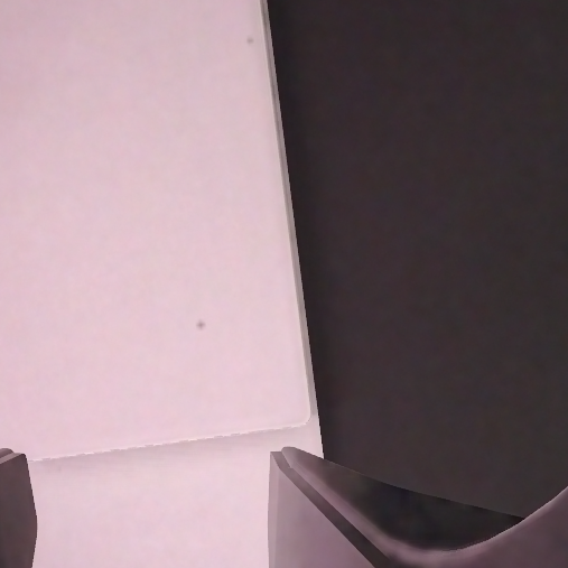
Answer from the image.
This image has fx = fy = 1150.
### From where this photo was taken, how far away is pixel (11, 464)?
10.4 cm

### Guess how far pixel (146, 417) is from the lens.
25.5 cm

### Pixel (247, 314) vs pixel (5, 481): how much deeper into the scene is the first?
15.6 cm

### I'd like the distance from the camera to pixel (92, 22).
25.4 cm

